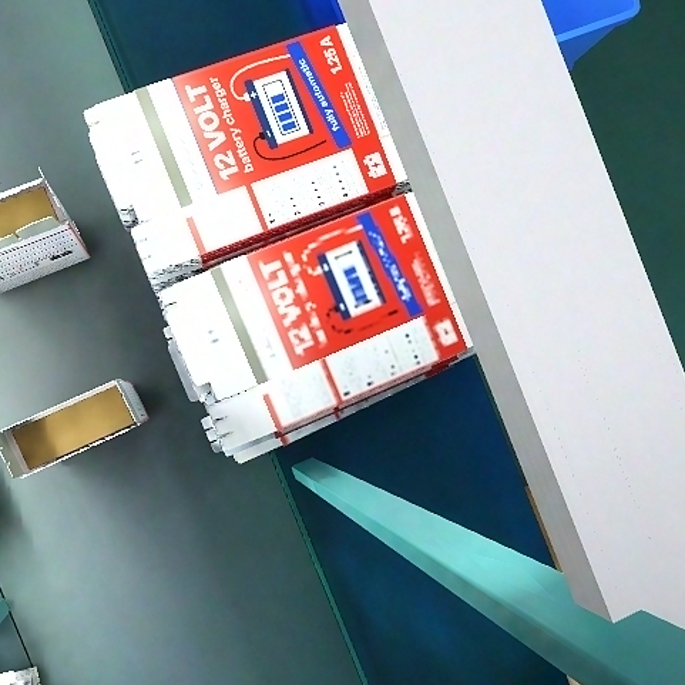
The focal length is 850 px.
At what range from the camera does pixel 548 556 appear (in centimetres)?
150.8

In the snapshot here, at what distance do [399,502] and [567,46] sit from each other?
2.987 feet

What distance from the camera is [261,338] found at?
3.577ft

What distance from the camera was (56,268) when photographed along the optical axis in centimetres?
136.6

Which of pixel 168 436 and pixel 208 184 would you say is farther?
pixel 168 436

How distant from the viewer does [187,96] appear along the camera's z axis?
1.09m

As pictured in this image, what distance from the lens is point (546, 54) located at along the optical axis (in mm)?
409

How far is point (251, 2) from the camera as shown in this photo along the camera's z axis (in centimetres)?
147.5

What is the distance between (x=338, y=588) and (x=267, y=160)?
0.74 meters

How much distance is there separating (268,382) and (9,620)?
2.083 ft

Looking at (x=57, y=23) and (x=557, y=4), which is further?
(x=557, y=4)

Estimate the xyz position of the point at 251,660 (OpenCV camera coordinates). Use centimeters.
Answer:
(-15.2, 53.0, 140.3)

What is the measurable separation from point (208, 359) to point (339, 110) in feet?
1.21

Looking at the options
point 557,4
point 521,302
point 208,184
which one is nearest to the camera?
point 521,302

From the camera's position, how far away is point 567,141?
408 mm

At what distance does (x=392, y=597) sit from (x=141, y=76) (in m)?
0.98

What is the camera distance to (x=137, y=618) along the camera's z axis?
1374 mm

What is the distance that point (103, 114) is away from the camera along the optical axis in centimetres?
107.4

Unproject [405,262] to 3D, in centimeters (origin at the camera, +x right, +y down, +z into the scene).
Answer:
(8.3, -10.5, 113.2)

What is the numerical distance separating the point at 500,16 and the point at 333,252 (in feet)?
2.35

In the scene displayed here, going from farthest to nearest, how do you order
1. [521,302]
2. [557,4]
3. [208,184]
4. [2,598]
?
[557,4] > [2,598] > [208,184] > [521,302]

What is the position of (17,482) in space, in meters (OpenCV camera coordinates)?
(-0.521, 0.224, 1.355)

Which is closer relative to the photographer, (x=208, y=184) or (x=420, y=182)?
(x=420, y=182)
